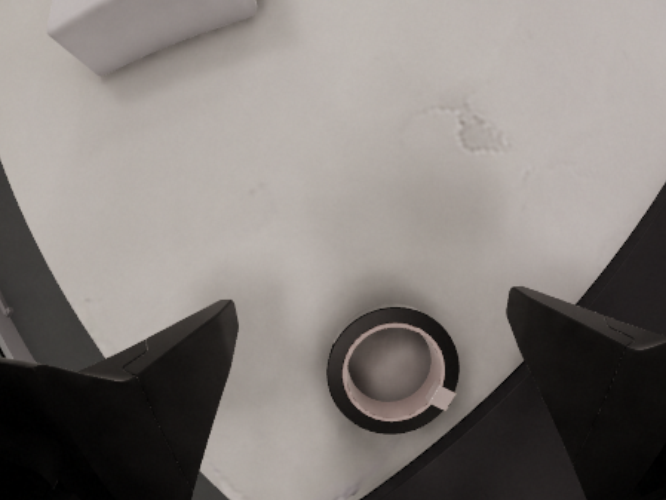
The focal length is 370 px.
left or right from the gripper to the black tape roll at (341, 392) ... left
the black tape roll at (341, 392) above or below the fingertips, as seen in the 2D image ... below
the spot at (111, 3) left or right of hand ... left
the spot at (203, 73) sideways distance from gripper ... left 3.3 inches
